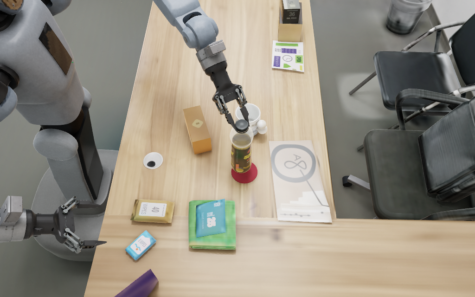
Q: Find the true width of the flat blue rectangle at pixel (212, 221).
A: 9 centimeters
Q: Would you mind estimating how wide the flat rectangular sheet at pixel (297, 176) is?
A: 17 centimeters
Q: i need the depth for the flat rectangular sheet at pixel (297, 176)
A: 135 centimeters
